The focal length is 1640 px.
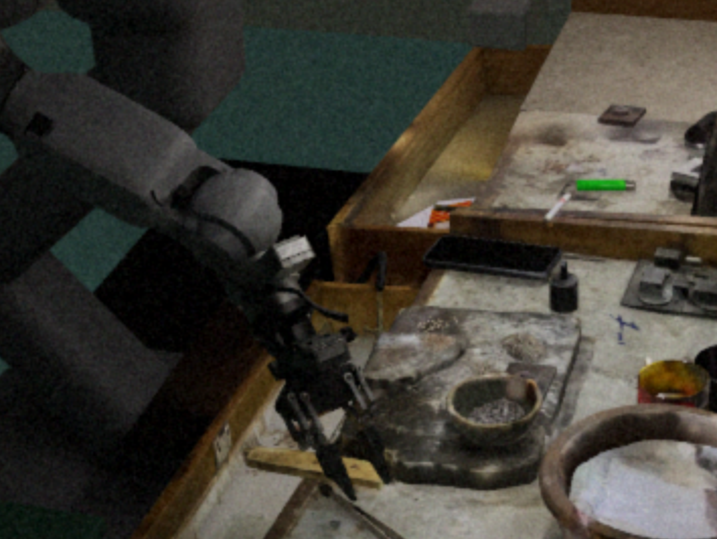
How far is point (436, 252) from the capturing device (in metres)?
2.080

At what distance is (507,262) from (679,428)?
0.508 meters

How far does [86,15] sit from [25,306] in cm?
53.9

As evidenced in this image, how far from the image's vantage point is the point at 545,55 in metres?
2.811

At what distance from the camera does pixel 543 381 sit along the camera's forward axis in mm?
1749

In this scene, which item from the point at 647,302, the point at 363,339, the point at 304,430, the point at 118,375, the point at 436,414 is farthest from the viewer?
the point at 118,375

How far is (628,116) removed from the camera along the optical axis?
96.03 inches

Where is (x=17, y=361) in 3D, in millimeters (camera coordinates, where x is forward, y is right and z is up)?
(2468, -513, -139)

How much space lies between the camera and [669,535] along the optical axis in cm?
145.8

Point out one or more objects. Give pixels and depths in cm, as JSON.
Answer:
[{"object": "round brown bowl", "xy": [713, 537], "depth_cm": 140.0}]

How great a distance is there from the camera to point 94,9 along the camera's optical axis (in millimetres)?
2066

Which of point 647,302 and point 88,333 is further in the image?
point 88,333

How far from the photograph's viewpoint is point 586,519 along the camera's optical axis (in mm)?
1426

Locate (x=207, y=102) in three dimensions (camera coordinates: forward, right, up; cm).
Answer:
(217.4, -19.9, 22.0)

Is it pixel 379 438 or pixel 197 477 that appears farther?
pixel 197 477

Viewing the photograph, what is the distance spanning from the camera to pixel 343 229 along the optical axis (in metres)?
2.273

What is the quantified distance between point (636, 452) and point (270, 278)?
0.390 meters

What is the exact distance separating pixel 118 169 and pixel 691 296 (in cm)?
73.7
